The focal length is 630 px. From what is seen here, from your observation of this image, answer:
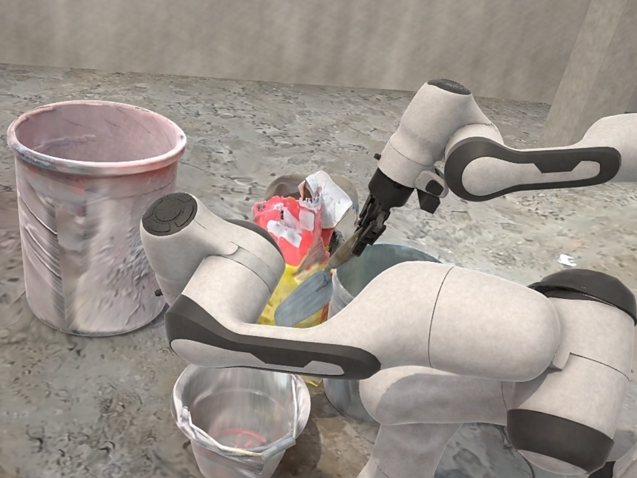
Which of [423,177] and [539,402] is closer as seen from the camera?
[539,402]

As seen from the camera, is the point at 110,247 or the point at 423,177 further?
the point at 110,247

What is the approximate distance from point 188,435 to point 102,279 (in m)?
0.53

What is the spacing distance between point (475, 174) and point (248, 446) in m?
0.89

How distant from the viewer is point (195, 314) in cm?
68.9

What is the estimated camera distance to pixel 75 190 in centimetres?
144.5

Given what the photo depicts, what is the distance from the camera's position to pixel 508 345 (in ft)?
1.95

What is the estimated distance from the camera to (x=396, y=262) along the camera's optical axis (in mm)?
1671

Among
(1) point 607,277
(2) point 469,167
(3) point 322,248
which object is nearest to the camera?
(1) point 607,277

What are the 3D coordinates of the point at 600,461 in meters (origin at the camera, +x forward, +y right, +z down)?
(0.621, 0.276, 0.218)

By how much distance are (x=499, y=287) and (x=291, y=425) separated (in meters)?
0.88

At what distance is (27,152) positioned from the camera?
141.4 cm

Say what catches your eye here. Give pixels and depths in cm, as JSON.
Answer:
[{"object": "large pinkish bucket", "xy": [86, 273], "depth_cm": 156.7}, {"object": "trowel", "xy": [302, 308], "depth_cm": 126.1}]

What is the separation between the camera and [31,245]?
1.57 metres

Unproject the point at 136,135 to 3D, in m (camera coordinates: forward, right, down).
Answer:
(1.804, -0.527, -0.299)

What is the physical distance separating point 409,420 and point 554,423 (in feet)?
1.04

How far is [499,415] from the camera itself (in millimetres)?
812

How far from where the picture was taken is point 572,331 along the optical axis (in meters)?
0.64
